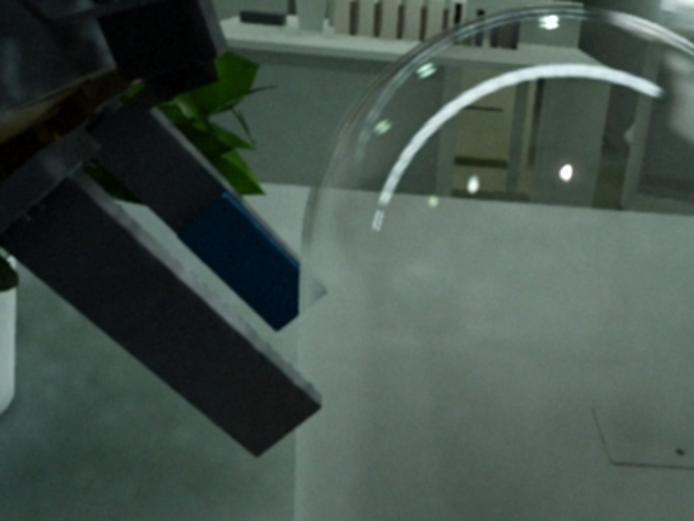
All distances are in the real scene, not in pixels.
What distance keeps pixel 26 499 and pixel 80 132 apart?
388 mm

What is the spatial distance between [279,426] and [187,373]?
27mm

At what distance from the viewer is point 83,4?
221 mm

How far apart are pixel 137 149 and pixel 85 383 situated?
0.416m

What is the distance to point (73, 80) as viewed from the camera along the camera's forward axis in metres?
0.180

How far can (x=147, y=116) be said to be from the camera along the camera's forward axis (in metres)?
0.240

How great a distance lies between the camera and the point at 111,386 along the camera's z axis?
2.008 feet

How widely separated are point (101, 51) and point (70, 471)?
0.380m

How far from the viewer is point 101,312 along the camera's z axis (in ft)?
0.602

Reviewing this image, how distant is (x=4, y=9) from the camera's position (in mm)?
175

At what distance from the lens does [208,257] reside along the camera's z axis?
0.254 metres

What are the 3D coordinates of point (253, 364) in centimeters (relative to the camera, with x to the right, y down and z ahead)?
(-2.2, 2.5, 19.0)

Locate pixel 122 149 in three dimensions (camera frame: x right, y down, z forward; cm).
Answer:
(-6.8, -3.4, 24.4)

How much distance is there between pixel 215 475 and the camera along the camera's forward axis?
0.512m

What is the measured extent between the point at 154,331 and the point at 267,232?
0.075 metres

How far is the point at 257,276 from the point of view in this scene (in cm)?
25.6

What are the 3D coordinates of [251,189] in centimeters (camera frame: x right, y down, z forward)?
(-5.4, -4.2, 45.7)
